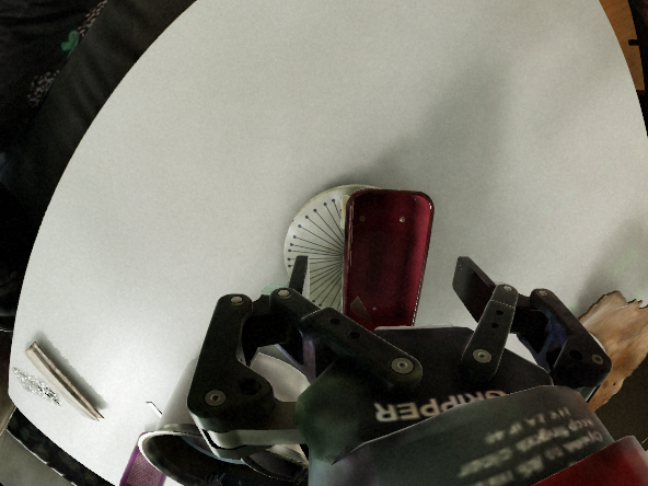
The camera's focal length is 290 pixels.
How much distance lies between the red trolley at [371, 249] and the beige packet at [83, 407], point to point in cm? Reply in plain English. Somewhere around 51.4 cm.
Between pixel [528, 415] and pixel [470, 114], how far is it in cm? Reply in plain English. The distance is about 19.7 cm.
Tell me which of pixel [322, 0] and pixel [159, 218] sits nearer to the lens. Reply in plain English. Should be pixel [322, 0].
